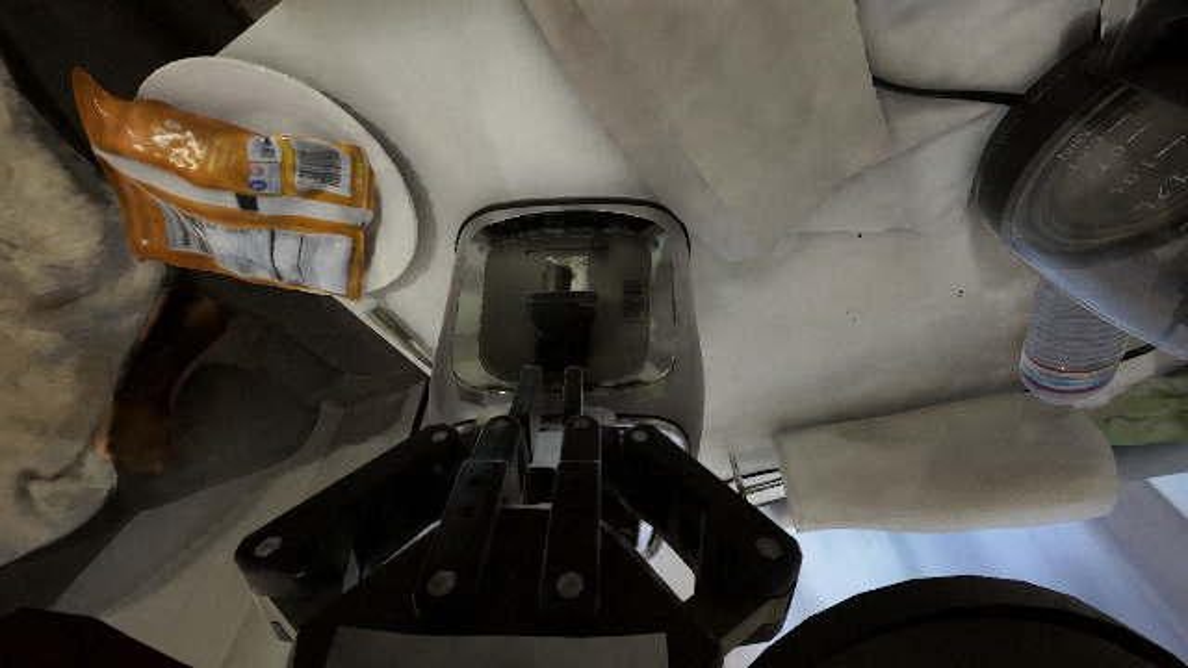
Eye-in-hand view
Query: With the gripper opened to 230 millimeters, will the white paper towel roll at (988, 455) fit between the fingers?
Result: Yep
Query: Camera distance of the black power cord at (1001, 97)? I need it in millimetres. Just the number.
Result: 262
